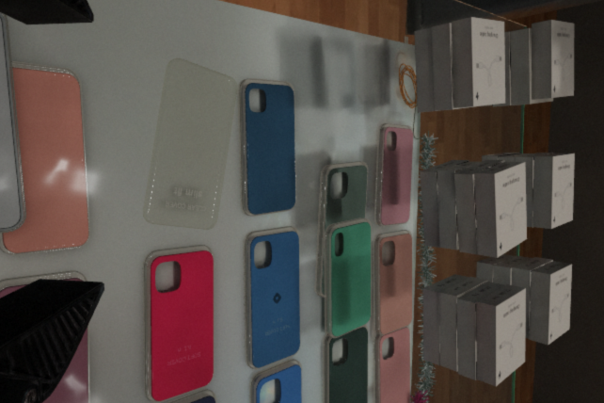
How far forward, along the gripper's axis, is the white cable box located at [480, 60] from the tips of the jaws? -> approximately 10.8 inches
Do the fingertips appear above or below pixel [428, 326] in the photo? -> above
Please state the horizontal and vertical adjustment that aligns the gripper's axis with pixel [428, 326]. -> right 8.6 inches, then down 7.2 inches
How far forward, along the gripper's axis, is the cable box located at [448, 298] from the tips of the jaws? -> approximately 11.6 inches
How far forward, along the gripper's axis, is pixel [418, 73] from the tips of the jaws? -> approximately 11.8 inches
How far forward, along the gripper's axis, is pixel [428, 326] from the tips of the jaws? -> approximately 12.3 inches
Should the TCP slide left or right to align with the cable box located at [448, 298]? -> right
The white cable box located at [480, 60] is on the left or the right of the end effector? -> right
